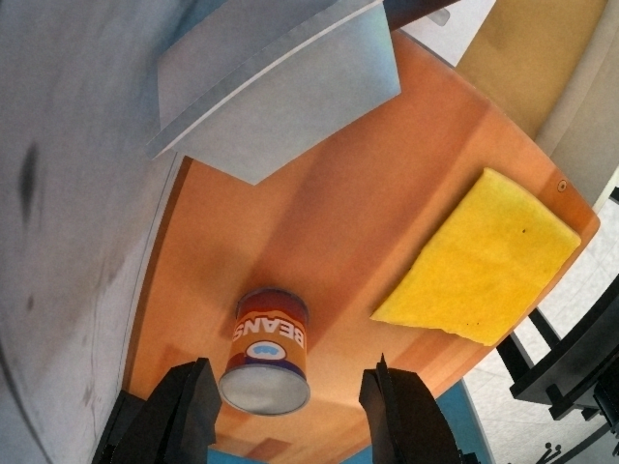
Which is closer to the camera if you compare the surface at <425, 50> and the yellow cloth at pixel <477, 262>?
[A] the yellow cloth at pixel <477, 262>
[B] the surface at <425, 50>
[B] the surface at <425, 50>

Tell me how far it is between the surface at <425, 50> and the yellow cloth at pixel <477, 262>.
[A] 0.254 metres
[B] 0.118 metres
[B] 0.118 metres

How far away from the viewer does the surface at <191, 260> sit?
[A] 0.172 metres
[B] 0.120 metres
[A] 0.172 metres

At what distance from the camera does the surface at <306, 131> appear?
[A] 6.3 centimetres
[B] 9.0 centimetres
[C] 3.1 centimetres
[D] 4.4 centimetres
[A] 6.3 centimetres

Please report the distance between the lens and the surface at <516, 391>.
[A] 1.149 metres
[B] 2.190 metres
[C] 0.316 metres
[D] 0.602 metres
[C] 0.316 metres

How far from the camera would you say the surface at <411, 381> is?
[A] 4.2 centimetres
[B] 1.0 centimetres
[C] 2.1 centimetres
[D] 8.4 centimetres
[D] 8.4 centimetres

